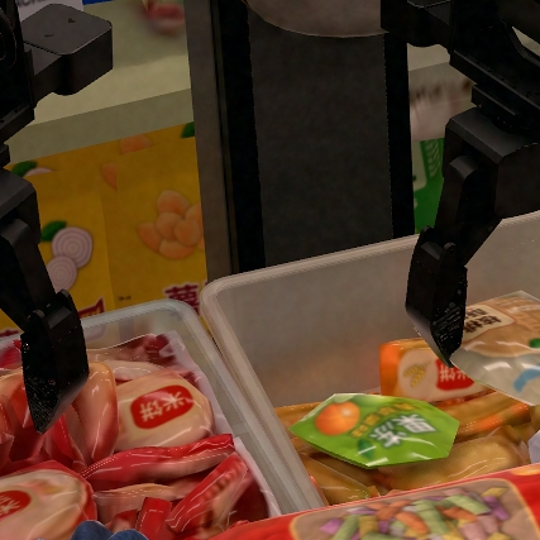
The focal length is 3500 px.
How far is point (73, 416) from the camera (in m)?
2.183
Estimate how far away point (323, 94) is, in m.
2.591
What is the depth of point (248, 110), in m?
2.576
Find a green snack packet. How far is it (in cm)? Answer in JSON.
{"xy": [392, 434], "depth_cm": 229.1}
